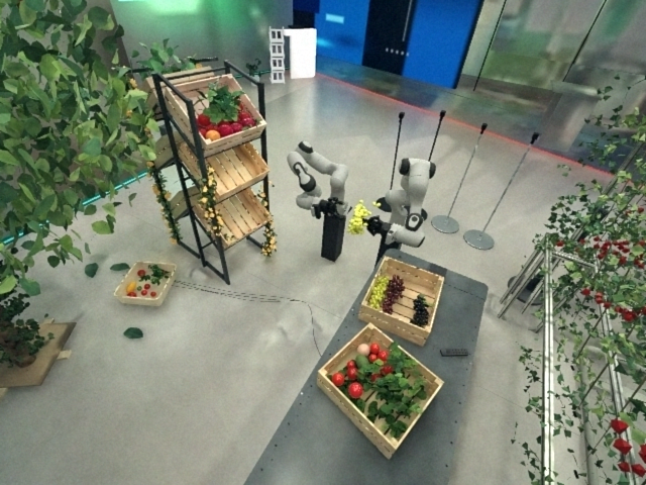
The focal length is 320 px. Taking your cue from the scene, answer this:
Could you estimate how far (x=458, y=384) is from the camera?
1.582m

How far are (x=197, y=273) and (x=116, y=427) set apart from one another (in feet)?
3.855

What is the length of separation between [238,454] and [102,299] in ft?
5.125

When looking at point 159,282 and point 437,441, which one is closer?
point 437,441

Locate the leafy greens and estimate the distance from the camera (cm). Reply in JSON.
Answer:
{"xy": [385, 410], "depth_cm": 140.2}

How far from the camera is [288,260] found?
282.0 centimetres

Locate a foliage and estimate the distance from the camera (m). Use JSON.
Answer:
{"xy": [223, 99], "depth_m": 1.801}

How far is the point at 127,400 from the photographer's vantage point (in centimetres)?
187.6

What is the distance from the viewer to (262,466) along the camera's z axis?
4.204 feet

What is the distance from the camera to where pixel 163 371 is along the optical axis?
2.018 metres

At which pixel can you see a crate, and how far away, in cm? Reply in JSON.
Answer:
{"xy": [239, 137], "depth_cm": 193.2}

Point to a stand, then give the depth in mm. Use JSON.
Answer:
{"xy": [474, 234], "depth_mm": 3219}

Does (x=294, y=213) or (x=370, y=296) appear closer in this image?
(x=370, y=296)

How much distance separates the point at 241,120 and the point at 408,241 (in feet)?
4.204

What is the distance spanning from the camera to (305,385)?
1.533 meters

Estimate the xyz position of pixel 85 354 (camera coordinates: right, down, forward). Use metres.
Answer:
(-1.553, 0.729, 2.071)

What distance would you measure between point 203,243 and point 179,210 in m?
0.487

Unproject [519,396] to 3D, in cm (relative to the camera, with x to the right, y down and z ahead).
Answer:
(125.9, 98.7, 203.2)

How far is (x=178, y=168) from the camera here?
81.03 inches

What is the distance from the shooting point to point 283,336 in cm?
225.0

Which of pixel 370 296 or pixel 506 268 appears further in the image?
pixel 506 268
